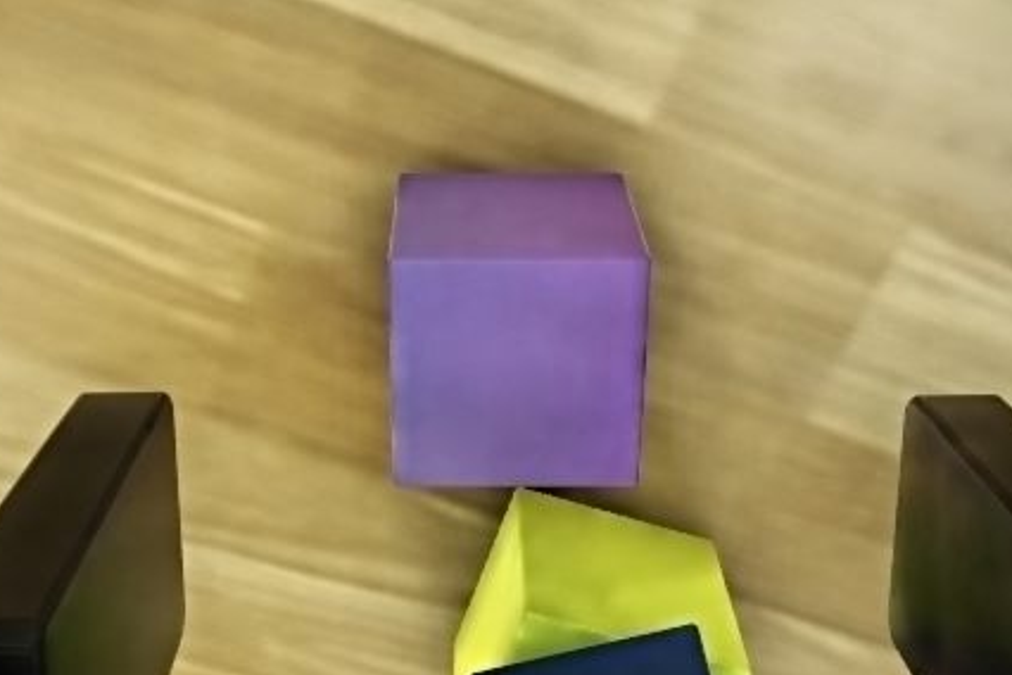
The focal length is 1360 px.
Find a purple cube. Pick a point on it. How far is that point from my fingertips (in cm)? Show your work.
Where the fingertips would meet: pixel (536, 482), depth ≈ 11.3 cm
Purple cube: pixel (547, 374), depth ≈ 13.4 cm
Forward = object depth - fingertip depth = 13.4 - 11.3 = 2.1 cm
Right of the fingertips ≈ 0.2 cm
Down from the fingertips ≈ -0.7 cm
Straight-line distance = sqrt(forward^2 + right^2 + down^2) = sqrt(2.1^2 + 0.2^2 + (-0.7)^2) = 2.2 cm
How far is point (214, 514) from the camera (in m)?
0.17
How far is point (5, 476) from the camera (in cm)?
16.8
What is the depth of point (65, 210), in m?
0.15
